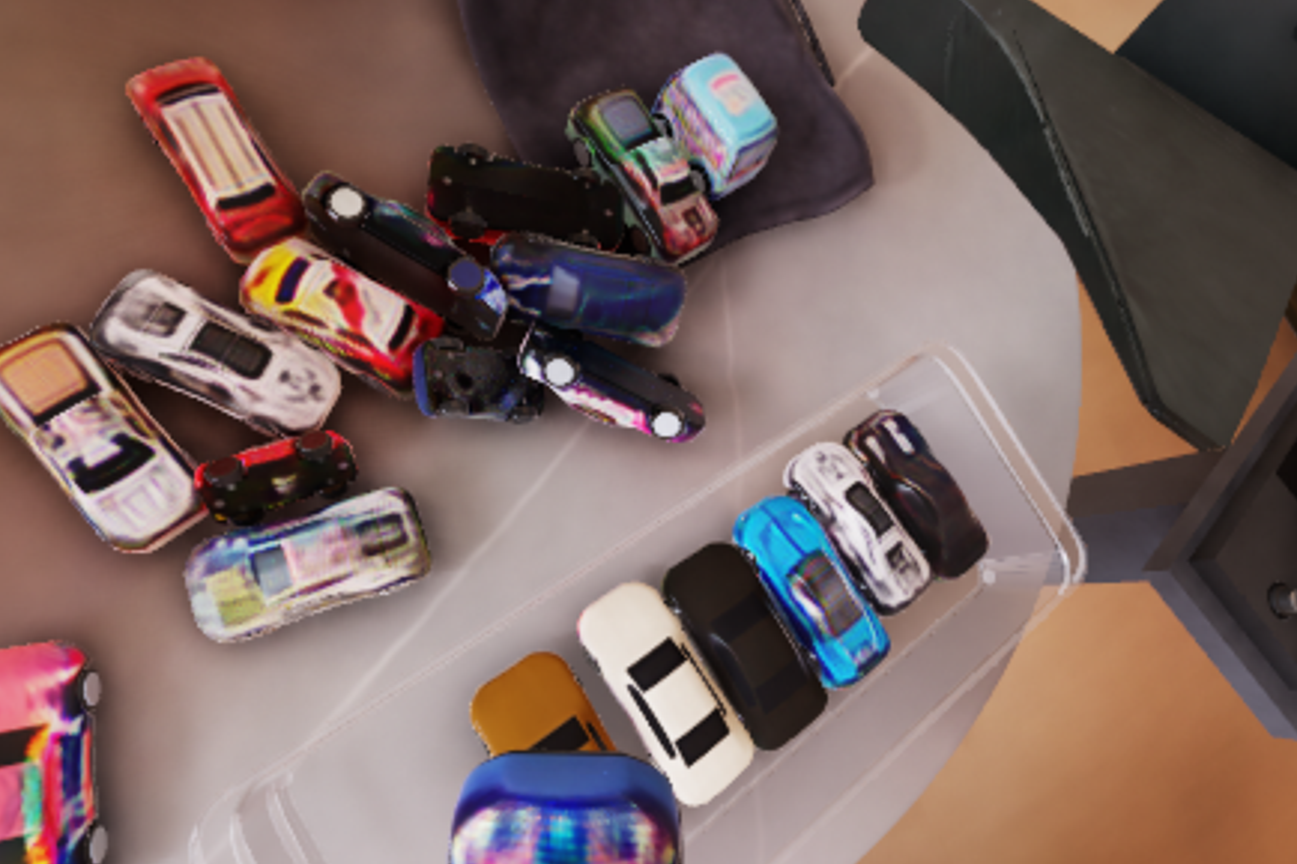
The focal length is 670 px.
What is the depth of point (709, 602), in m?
0.222
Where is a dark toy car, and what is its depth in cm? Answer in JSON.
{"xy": [458, 282], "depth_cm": 20.3}
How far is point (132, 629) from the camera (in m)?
0.190
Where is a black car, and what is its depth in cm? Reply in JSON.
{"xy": [892, 440], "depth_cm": 25.5}
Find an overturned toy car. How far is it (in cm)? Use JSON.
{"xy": [593, 210], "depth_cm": 23.6}
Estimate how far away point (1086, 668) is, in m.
0.758
